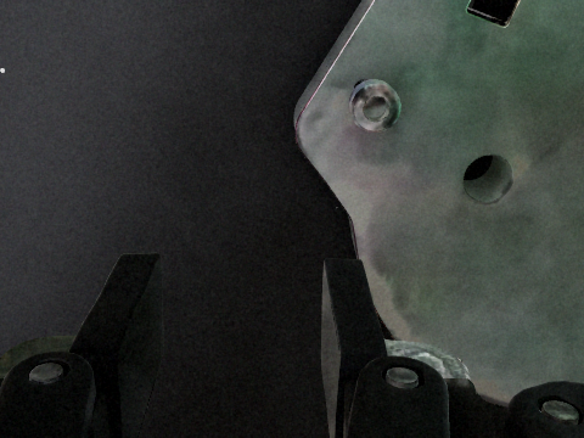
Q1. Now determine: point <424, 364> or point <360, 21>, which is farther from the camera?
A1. point <360, 21>

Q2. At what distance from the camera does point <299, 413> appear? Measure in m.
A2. 0.260 m

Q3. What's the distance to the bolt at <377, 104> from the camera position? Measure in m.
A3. 0.176 m

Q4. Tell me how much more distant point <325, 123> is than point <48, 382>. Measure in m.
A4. 0.112 m

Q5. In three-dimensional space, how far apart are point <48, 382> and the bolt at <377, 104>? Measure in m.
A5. 0.117 m

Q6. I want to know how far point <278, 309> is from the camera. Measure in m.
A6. 0.244 m

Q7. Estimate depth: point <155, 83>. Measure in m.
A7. 0.214 m

